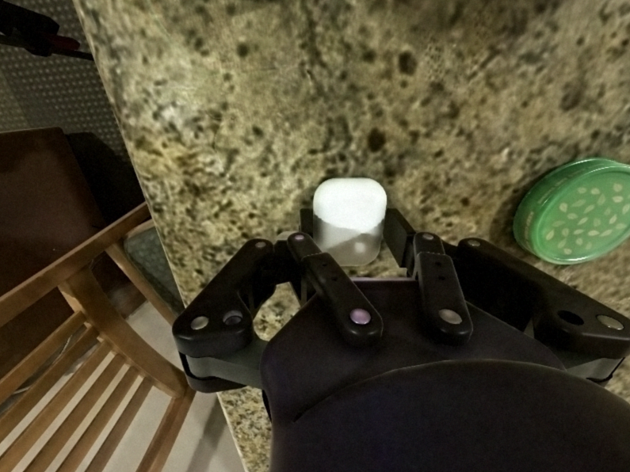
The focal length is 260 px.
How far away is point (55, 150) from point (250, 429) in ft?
3.84

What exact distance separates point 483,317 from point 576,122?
0.496 feet

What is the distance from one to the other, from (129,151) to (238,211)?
0.08 m

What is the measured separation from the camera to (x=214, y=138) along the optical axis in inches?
5.83

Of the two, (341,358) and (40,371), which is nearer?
(341,358)

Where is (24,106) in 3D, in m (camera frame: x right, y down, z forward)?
(-1.191, -0.530, 0.929)

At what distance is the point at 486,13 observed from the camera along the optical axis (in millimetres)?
128

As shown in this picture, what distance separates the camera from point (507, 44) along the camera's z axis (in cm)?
13.6

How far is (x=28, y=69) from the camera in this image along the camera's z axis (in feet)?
2.86

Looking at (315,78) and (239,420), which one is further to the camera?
(239,420)

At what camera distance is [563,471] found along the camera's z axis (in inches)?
1.26

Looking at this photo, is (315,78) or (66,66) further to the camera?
(66,66)

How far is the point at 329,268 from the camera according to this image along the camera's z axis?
0.10 meters

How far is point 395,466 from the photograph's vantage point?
35 millimetres

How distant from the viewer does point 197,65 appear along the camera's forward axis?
0.13m

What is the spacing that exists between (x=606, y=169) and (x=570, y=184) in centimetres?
1.8

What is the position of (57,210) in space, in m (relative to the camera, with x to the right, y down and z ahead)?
(-0.944, -0.097, 0.862)
